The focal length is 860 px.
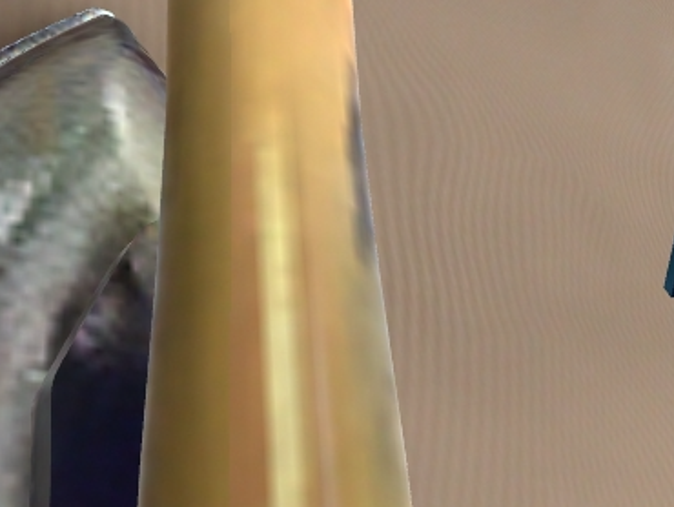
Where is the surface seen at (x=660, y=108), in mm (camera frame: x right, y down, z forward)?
(137, -61, 368)

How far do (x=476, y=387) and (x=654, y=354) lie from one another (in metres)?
0.09

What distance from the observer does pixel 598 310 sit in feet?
0.97

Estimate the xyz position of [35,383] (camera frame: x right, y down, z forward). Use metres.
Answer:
(-0.052, 0.022, 0.146)

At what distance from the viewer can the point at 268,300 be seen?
9.1cm

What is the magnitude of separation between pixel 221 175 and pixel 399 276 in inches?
6.00

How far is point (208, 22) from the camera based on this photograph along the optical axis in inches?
4.50

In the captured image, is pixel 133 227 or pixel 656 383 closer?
pixel 133 227

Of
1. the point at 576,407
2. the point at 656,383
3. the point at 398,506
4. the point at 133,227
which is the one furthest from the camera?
the point at 656,383

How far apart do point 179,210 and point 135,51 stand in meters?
0.10

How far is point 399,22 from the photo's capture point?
0.973 feet

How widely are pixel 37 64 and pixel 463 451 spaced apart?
0.15 m

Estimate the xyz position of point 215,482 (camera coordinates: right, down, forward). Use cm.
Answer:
(-1.2, 2.2, 8.2)

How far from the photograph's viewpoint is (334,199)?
102 millimetres

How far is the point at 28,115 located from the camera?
172 millimetres

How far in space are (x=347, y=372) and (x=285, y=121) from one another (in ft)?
0.11

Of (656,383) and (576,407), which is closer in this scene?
(576,407)

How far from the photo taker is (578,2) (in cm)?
36.8

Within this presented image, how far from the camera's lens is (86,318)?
0.464 ft

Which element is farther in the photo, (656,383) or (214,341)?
(656,383)

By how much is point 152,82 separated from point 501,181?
0.14 m

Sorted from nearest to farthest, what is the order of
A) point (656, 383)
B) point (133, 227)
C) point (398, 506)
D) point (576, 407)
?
point (398, 506), point (133, 227), point (576, 407), point (656, 383)

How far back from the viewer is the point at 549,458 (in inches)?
9.90
